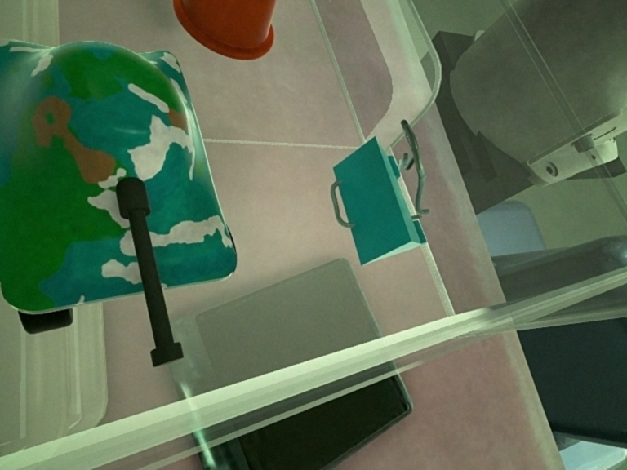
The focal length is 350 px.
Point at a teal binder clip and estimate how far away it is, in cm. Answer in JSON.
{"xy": [366, 215], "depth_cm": 9.6}
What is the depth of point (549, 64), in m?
0.273
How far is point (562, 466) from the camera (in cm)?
24.8
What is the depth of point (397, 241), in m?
0.089
